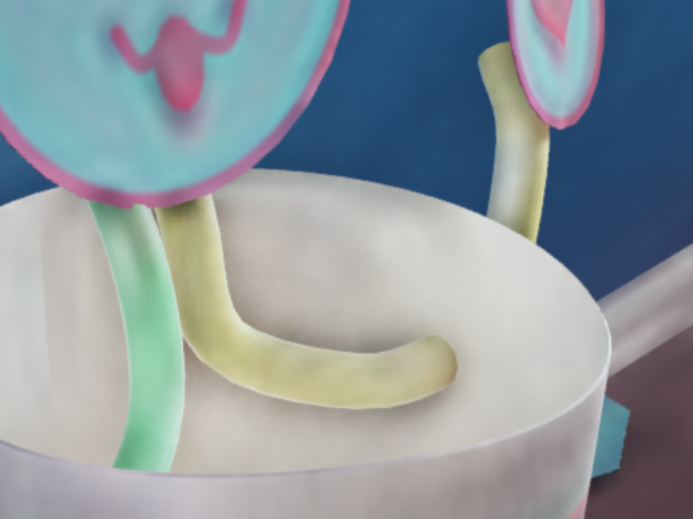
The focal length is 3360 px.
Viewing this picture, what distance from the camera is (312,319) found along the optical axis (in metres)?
0.375

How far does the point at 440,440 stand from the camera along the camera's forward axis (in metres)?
0.372

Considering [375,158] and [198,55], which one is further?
[375,158]

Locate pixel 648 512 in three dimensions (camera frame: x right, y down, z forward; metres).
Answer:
(0.040, 0.034, 0.450)

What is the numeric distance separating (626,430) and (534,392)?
0.351 ft

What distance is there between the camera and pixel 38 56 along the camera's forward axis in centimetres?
32.0

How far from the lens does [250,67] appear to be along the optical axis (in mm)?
340

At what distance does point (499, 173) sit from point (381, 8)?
1.60 inches

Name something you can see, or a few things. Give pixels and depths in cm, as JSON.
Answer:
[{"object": "cup", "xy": [228, 476], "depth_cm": 30.6}]

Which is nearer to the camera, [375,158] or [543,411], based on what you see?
[543,411]

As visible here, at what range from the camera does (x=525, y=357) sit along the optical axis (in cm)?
36.0

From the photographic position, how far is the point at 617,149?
463 millimetres

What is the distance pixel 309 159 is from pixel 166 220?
0.070m

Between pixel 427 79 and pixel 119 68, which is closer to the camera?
pixel 119 68

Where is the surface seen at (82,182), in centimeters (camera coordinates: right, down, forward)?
(-2.6, -0.7, 32.6)

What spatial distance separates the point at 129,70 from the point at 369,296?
0.180 feet

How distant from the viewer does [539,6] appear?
0.374 metres

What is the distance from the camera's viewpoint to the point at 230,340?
350 mm
